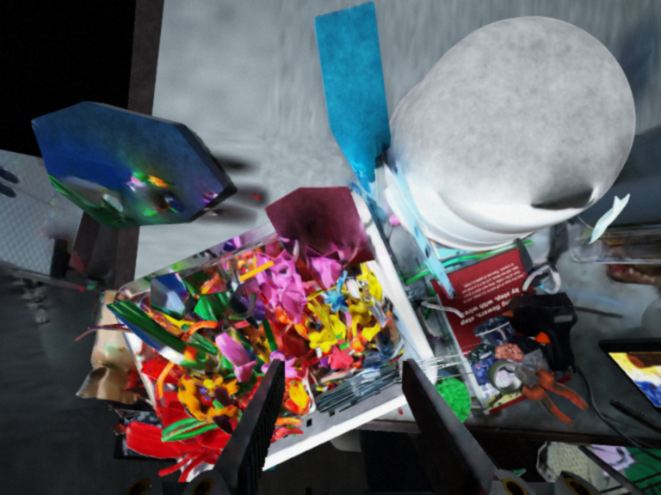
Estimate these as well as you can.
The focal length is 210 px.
[INFO] camera range to the flat teal strip @ <352, 115>: 35.3 cm
[INFO] the white basin @ <553, 116> z-depth: 25.5 cm
[INFO] deeper object, pixel <499, 465> vs pixel <475, 37>: Pixel <499, 465>
[INFO] pixel <348, 265> camera depth: 30.6 cm
[INFO] more distant: pixel <528, 183> or pixel <627, 211>: Pixel <627, 211>
[INFO] pixel <249, 249> distance from lens: 32.1 cm
[INFO] range to pixel <497, 292>: 36.2 cm
[INFO] distance between the flat teal strip @ <352, 115> and pixel <528, 183>: 26.5 cm
